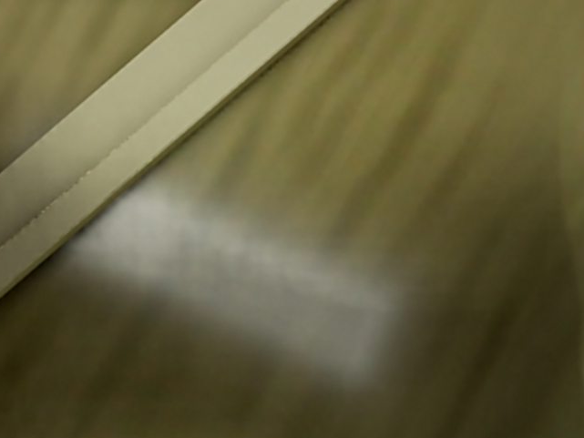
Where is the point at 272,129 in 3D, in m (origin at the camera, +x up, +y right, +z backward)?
(0.013, -0.003, -0.159)

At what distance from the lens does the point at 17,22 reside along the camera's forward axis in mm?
161

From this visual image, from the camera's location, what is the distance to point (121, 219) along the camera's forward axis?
0.519ft

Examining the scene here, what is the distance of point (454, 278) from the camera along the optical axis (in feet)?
0.51

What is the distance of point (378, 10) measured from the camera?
0.16 m

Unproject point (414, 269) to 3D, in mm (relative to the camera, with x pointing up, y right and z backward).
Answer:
(-7, 18, -156)

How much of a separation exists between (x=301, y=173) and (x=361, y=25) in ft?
0.08

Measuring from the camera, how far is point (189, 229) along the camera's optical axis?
0.517 feet

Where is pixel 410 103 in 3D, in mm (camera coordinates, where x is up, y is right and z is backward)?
(17, 18, -158)

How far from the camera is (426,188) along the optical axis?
0.16m

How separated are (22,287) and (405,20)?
0.07m

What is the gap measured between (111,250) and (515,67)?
6.6 centimetres

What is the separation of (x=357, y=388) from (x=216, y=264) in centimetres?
2.7

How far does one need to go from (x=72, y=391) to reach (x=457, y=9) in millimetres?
81

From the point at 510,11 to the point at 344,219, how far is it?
0.131ft

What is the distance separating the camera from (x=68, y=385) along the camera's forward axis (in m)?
0.16

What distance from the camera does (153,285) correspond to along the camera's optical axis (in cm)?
15.7

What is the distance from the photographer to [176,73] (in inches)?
6.19
